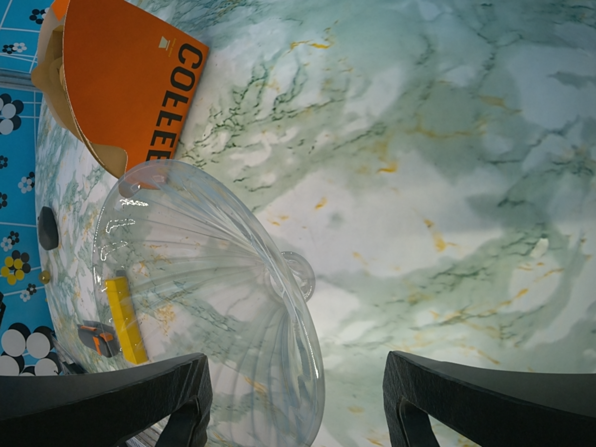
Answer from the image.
[request] Would the black computer mouse at (x=46, y=227) be farther from the viewpoint than the spot at pixel (x=403, y=347)?
A: No
B: Yes
[reply] B
[request] From the camera, how far is the spot at pixel (x=176, y=143)?
A: 9.1 cm
B: 38.5 cm
C: 18.7 cm
D: 4.4 cm
[reply] C
[request] The spot at pixel (x=75, y=233) is how far from the camera?
A: 7.9 cm
B: 15.8 cm
C: 31.6 cm
[reply] C
[request] What's the z-distance of the spot at pixel (x=506, y=112) from the camera?
A: 4.8 cm
B: 9.7 cm
[reply] B
[request] What's the z-distance of the spot at pixel (x=493, y=331) from the camera?
A: 4.8 cm
B: 10.5 cm
[reply] B
[request] Give the depth of the spot at pixel (x=452, y=34) relative to the camera.
A: 10.3 cm
B: 2.9 cm
C: 5.4 cm
[reply] A
[request] Is the camera more than 25 cm away from the spot at pixel (x=482, y=345)?
A: No
B: Yes
[reply] A
